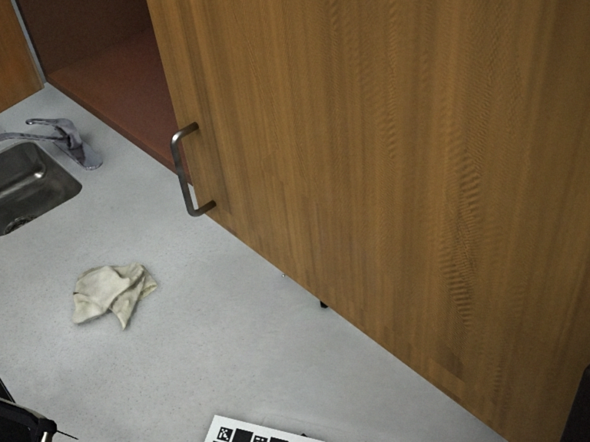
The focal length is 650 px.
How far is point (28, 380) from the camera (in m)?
1.236
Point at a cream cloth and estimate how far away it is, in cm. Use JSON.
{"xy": [122, 282], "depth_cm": 133.5}
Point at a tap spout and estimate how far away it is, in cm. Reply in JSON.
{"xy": [73, 140], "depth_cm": 177.3}
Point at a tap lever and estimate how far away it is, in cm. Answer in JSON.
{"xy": [57, 123], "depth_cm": 172.4}
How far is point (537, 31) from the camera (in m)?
0.299
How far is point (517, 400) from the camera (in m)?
0.456
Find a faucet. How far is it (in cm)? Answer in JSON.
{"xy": [87, 154], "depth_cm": 176.4}
